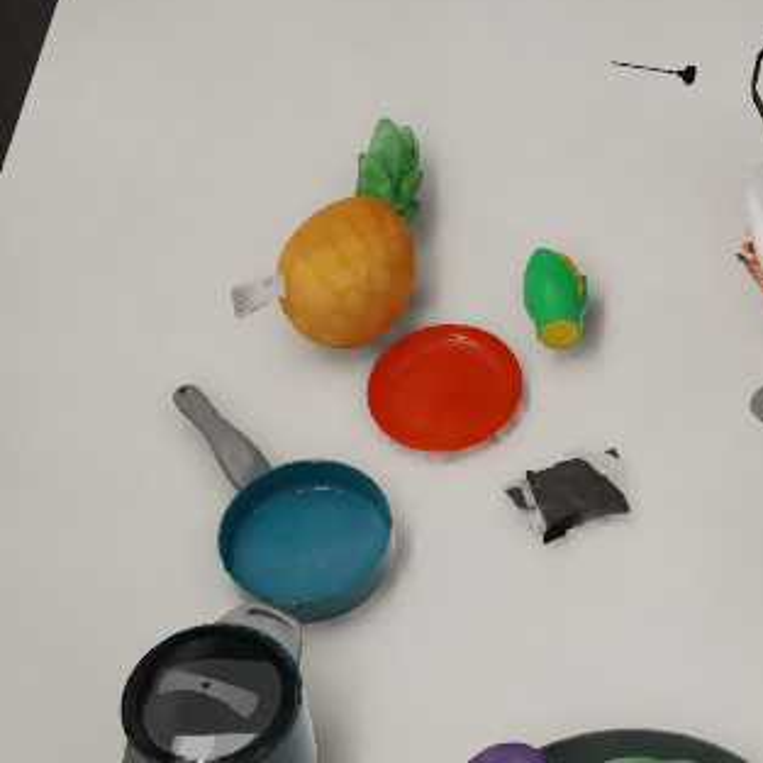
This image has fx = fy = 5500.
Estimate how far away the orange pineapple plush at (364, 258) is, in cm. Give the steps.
Real size ≈ 8.4 cm
Edge pixels: (313, 214), (409, 298)
Apparent size = √((409 − 313)² + (298 − 214)²) = 128 px
Distance = focal length × real size ÷ apparent size = 5500 × 8.4 ÷ 128 = 360.9 cm
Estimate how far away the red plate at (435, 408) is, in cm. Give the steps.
Real size ≈ 10.3 cm
Edge pixels: (375, 422), (513, 353)
Apparent size = √((513 − 375)² + (422 − 353)²) = 154 px
Distance = focal length × real size ÷ apparent size = 5500 × 10.3 ÷ 154 = 367.9 cm
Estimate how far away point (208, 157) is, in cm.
374.8
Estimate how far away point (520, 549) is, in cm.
353.2
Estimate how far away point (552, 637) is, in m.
3.489
